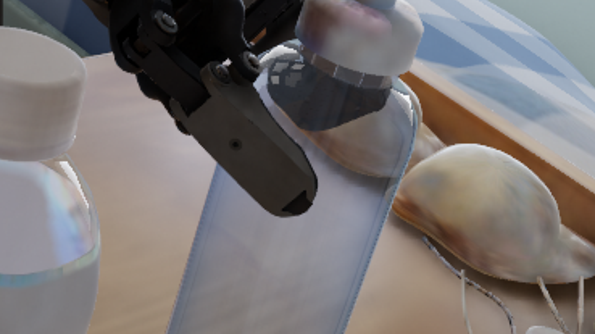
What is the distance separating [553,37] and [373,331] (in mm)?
871

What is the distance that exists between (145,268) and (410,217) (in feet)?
0.542

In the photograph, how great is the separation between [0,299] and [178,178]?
0.396m

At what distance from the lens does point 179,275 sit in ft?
1.963

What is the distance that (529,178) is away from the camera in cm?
69.7

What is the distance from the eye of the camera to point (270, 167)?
1.402 ft

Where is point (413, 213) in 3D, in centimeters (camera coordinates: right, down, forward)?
(6.2, 2.5, 69.6)

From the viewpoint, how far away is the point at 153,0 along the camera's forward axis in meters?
0.421

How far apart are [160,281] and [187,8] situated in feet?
0.583

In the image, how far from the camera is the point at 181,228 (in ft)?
2.076

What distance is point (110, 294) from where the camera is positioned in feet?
1.869

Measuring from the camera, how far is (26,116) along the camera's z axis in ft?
0.884

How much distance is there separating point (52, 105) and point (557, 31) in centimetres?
122.0

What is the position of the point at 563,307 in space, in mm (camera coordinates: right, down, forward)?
(140, 74, 680)

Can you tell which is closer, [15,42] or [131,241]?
[15,42]

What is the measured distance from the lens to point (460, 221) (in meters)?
0.683

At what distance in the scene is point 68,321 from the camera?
29.4 centimetres

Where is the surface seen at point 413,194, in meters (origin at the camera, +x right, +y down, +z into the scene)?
(0.062, 0.015, 0.695)

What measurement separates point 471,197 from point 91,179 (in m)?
0.197
